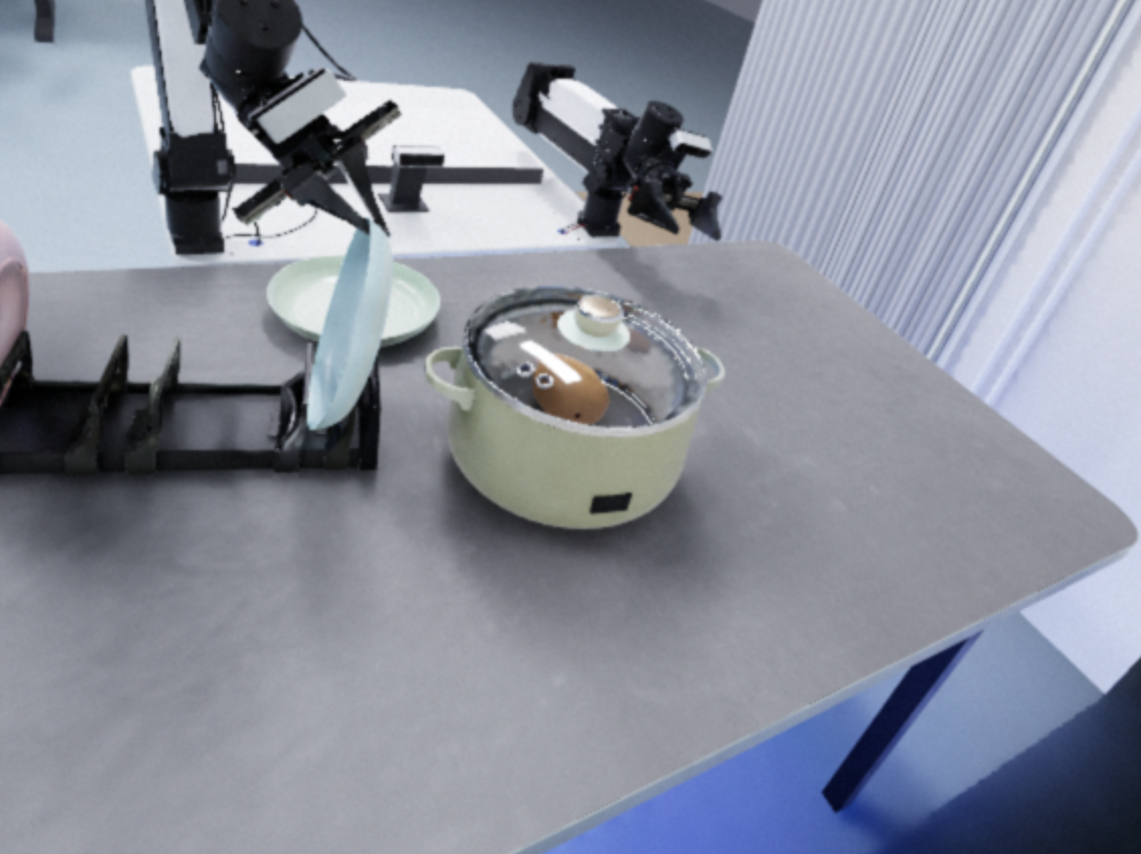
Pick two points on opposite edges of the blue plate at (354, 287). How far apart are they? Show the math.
True span ≈ 17.4 cm
Edge pixels: (329, 425), (379, 226)
Apparent span = √((379 − 329)² + (425 − 226)²) = 205 px
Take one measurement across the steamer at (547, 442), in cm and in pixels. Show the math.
True span ≈ 23.1 cm
Edge pixels: (446, 417), (680, 476)
Apparent span = √((680 − 446)² + (476 − 417)²) = 241 px
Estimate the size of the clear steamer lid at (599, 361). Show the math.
True span ≈ 23.4 cm
Edge pixels: (464, 335), (706, 383)
Apparent span = √((706 − 464)² + (383 − 335)²) = 247 px
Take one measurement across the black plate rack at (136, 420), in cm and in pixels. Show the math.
True span ≈ 12.8 cm
Edge pixels: (177, 337), (180, 470)
Apparent span = √((180 − 177)² + (470 − 337)²) = 133 px
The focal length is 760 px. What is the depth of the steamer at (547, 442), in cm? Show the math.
Depth = focal length × true span / apparent span = 760 × 23.1 / 241 = 72.8 cm
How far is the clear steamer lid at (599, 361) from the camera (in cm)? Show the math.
Depth = focal length × true span / apparent span = 760 × 23.4 / 247 = 72.0 cm
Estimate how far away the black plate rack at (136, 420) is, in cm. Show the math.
Depth = focal length × true span / apparent span = 760 × 12.8 / 133 = 73.1 cm
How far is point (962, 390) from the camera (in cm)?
113.9
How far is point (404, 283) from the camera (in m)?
1.002
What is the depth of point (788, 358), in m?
1.098
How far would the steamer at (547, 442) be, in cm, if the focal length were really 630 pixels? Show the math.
Depth = focal length × true span / apparent span = 630 × 23.1 / 241 = 60.4 cm
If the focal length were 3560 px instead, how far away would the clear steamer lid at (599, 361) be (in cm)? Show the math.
Depth = focal length × true span / apparent span = 3560 × 23.4 / 247 = 337.3 cm
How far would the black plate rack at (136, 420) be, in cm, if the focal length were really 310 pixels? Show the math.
Depth = focal length × true span / apparent span = 310 × 12.8 / 133 = 29.8 cm
